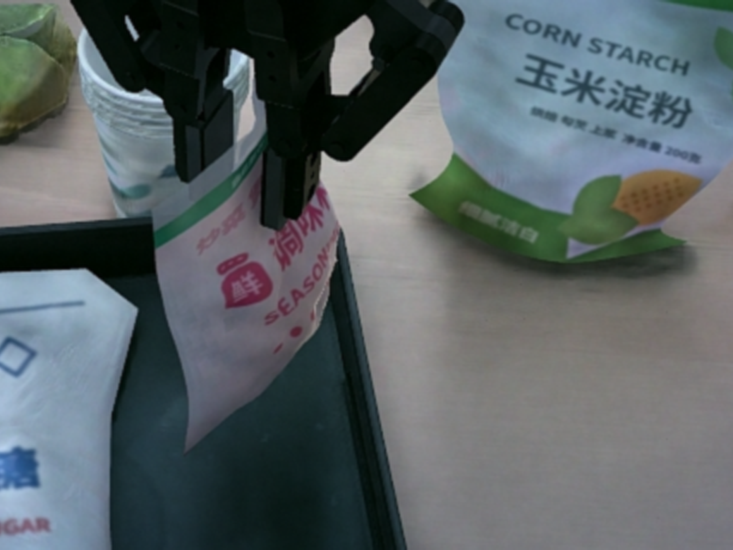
Operator: What distance separates point x=407, y=274 from the camera? Use centimeters.
Robot: About 71.4 centimetres.
Operator: Please identify which of point x=371, y=11 and the small white packet located at x=239, y=341 is nearest the camera.
Robot: The nearer one is point x=371, y=11.
Operator: What's the camera's distance to point x=91, y=48? Use centimeters.
Robot: Maybe 66.7 centimetres.
Operator: Which of point x=562, y=126 and point x=210, y=334 is at the greater distance from the camera?
Robot: Point x=562, y=126, it's more distant.
Operator: checking depth order, point x=512, y=519 or point x=265, y=284 nearer the camera?
Robot: Point x=265, y=284 is nearer the lens.
Operator: Estimate the distance that separates the small white packet located at x=239, y=341 and point x=265, y=284. Use centimeters.
Robot: The distance is about 2.6 centimetres.
